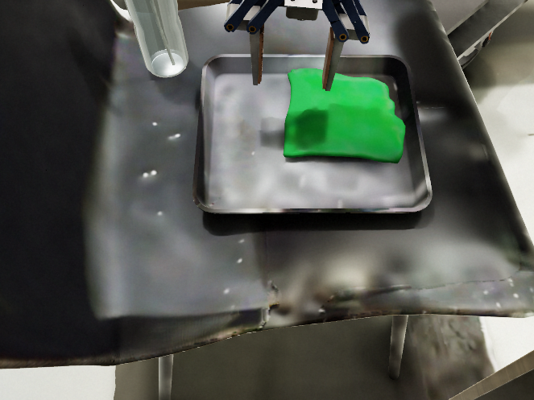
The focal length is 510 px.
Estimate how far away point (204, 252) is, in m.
0.463
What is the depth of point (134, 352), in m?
0.408
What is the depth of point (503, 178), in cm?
50.5
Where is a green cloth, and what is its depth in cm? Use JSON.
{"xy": [370, 111], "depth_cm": 50.8}
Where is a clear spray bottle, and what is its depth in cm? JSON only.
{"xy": [171, 58], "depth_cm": 53.5}
